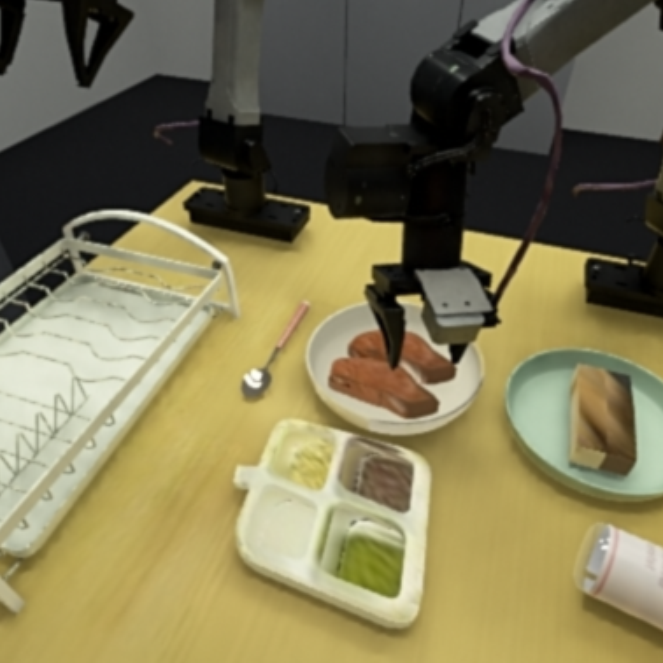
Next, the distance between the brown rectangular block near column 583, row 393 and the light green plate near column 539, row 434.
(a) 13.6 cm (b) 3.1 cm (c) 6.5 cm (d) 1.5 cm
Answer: (c)
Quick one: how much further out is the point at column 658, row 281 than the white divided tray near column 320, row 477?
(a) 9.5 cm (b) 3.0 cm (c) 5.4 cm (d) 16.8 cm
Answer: (d)
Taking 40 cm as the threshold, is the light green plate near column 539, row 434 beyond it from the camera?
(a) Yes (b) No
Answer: (a)
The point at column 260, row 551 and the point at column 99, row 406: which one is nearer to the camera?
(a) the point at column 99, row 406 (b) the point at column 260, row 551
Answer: (b)
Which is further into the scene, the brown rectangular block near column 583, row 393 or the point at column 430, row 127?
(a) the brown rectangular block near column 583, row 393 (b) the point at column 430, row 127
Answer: (a)
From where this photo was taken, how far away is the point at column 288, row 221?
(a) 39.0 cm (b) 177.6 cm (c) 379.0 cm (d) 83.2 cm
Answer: (d)
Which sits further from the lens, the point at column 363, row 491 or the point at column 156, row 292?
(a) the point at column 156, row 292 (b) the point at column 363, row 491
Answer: (a)
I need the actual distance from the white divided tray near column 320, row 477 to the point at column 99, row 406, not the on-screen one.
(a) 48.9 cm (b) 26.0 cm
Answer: (b)
